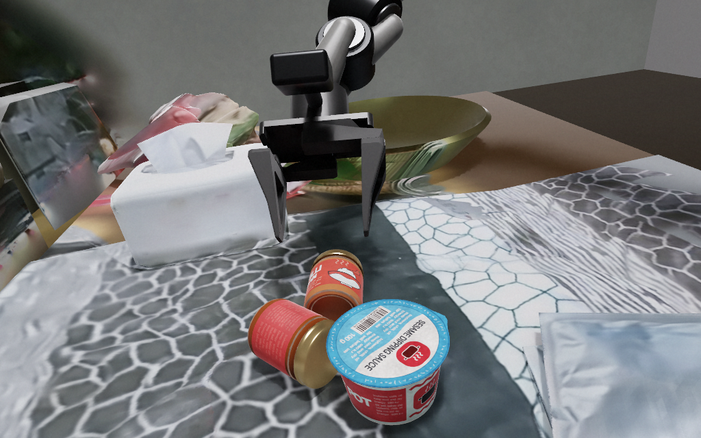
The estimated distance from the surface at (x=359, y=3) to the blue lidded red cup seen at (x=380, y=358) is 344 mm.
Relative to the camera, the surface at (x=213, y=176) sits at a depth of 463 mm.
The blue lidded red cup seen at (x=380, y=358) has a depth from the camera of 268 mm.
